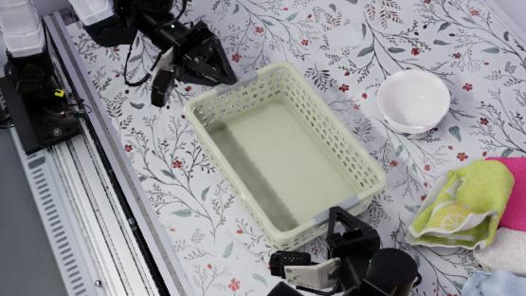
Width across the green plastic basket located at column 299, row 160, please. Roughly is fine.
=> 0.2 meters.
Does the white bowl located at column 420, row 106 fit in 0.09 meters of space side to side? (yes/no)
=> No.
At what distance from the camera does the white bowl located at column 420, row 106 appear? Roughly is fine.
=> 1.3 meters.
